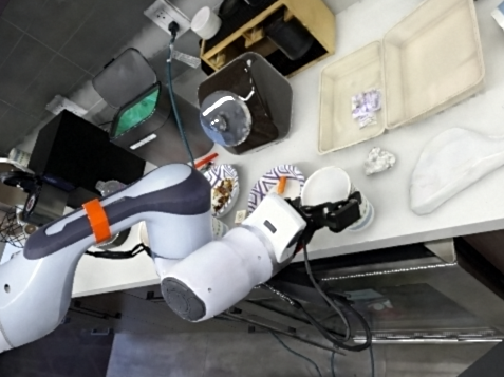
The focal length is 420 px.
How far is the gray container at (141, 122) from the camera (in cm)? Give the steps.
True size ≈ 33.8 cm
Edge pixels: (120, 54), (154, 165)
Size in pixels = sqrt((154 - 120)^2 + (165 - 54)^2) = 116 px
Distance = focal length * true size / size in pixels = 420 * 33.8 / 116 = 122.4 cm
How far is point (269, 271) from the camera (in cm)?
57.0
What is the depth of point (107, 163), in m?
1.378
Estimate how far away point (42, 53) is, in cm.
130.4
